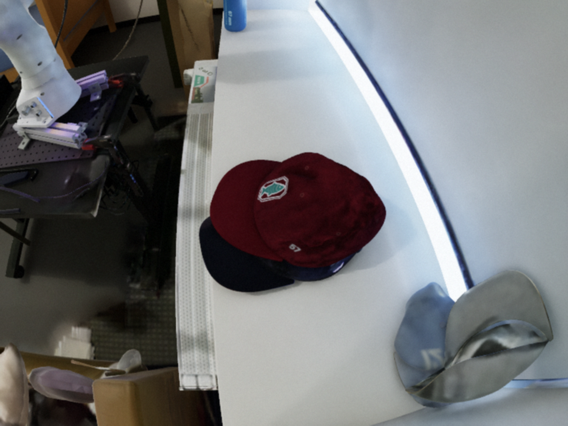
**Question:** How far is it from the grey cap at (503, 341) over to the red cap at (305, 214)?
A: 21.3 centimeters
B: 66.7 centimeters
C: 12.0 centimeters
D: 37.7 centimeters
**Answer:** D

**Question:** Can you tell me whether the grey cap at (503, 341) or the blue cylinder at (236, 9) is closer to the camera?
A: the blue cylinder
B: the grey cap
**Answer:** B

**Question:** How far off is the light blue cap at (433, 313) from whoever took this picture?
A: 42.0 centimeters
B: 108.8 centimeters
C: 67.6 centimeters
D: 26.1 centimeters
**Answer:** A

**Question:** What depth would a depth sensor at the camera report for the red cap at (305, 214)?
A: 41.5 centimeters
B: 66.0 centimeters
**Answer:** A

